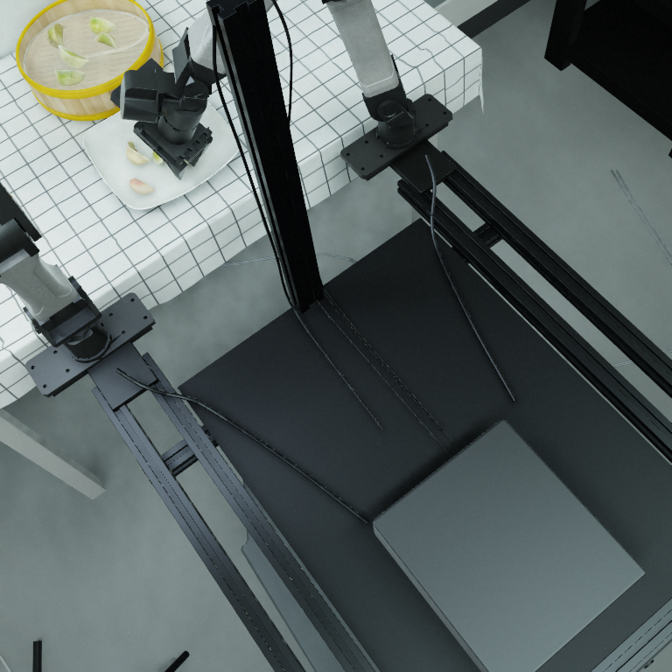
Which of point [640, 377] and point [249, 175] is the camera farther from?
point [640, 377]

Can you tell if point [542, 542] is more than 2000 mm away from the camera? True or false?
false

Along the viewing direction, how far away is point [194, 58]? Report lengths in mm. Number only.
1033

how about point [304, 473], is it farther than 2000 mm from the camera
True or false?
false

